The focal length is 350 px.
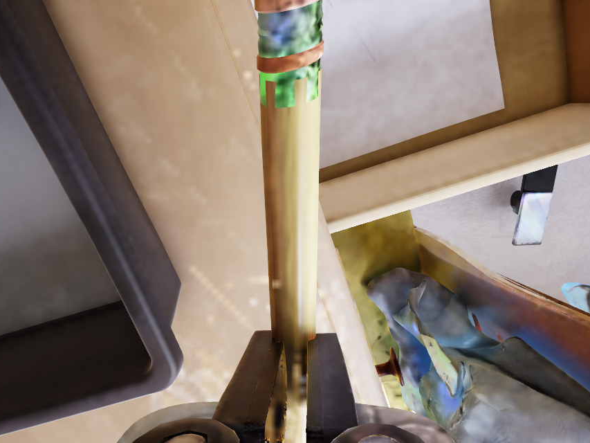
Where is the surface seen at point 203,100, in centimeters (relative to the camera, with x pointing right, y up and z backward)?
(-3.6, 4.8, -14.1)

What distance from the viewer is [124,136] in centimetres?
14.7

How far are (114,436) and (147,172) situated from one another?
6.02 inches

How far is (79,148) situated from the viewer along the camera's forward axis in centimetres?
10.2

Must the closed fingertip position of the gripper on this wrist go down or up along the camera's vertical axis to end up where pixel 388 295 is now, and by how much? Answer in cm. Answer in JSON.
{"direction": "down", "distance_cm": 5.2}

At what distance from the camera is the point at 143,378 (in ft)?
0.400

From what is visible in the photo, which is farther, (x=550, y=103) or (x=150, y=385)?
(x=550, y=103)

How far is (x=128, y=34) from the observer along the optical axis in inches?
5.31

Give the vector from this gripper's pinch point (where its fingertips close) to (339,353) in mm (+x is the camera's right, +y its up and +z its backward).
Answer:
(8, 10, 13)

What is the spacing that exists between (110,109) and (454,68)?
0.810 ft

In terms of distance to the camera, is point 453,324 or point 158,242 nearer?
point 158,242

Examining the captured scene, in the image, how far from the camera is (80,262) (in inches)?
6.50

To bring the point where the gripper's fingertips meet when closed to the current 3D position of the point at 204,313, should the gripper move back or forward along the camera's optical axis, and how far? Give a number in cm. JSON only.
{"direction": "forward", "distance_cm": 9.4}

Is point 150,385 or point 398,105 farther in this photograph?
point 398,105

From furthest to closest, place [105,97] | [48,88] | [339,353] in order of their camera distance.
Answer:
1. [105,97]
2. [48,88]
3. [339,353]

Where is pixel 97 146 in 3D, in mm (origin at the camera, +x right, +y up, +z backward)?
(-70, 27, -130)

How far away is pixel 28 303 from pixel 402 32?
0.290 meters

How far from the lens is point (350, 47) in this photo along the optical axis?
10.63 inches

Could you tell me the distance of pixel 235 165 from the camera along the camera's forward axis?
14.9 centimetres

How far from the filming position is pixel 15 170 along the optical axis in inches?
6.01

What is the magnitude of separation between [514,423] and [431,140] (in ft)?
0.715

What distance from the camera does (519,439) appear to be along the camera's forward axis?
23.2cm

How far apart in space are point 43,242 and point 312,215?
0.505ft

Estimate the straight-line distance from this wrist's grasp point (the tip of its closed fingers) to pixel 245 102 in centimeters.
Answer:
10.5

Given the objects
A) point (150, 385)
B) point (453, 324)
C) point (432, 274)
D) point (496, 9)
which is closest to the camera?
point (150, 385)

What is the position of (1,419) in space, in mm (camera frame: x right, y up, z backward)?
(-105, -71, -132)

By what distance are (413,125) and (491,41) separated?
8.2 centimetres
